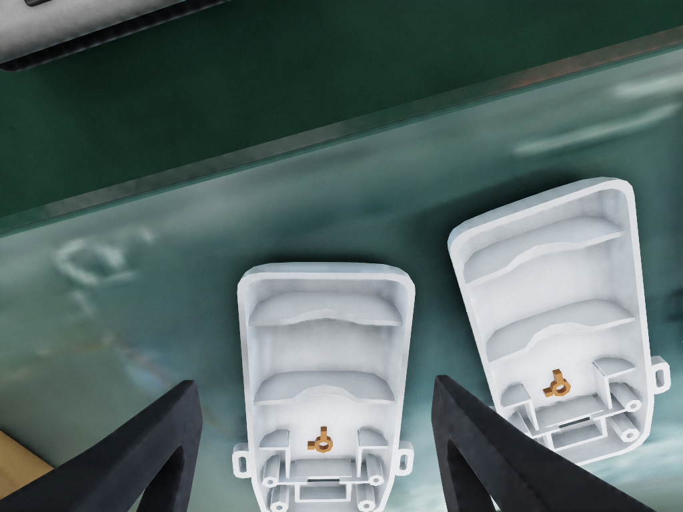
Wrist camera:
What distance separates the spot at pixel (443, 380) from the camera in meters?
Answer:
0.105 m
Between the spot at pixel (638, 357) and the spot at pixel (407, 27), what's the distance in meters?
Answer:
0.761 m
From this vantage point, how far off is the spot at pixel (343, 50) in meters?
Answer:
0.778 m
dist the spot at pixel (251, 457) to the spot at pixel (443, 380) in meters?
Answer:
0.064 m
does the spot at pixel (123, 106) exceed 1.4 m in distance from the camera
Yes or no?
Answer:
No
